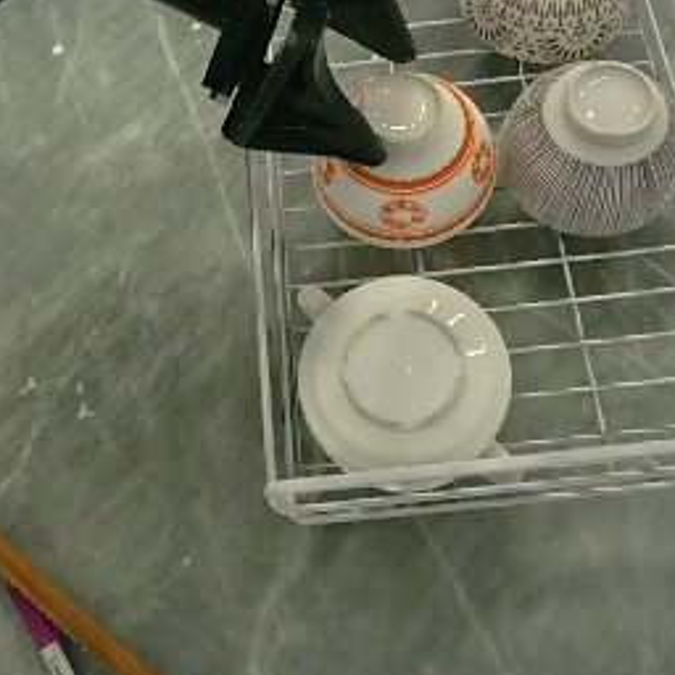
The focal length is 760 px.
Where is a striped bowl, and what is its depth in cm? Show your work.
Pixel: (605, 130)
Edge pixels: (591, 60), (591, 237)
Apparent size = 237 − 60 = 177 px
Actual size ≈ 9.9 cm
Depth = focal length × actual size ÷ apparent size = 760 × 9.9 ÷ 177 = 42.5 cm
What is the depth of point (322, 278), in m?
0.503
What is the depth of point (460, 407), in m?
0.368
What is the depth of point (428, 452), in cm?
36.4
